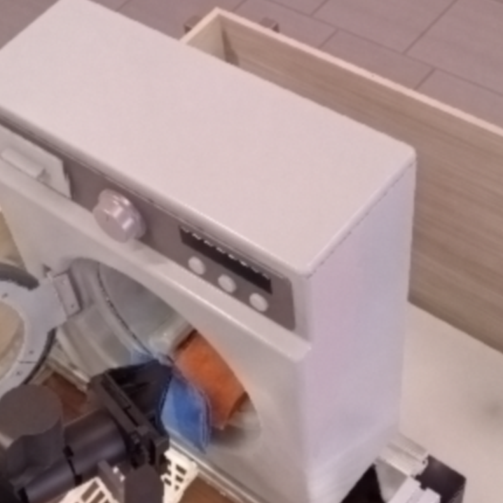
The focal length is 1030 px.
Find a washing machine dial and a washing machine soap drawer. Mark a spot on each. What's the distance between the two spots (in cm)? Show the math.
Washing machine dial: pixel (126, 222), depth ≈ 83.9 cm
Washing machine soap drawer: pixel (53, 166), depth ≈ 88.6 cm
Difference across the image ≈ 8.2 cm
Depth difference = 88.6 - 83.9 = 4.7 cm
Total distance = sqrt(difference across the image^2 + depth difference^2) = sqrt(8.2^2 + 4.7^2) = 9.5 cm
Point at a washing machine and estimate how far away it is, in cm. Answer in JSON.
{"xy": [290, 289], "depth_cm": 75.4}
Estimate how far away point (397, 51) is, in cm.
274.4
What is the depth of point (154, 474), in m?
0.889
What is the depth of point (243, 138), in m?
0.808
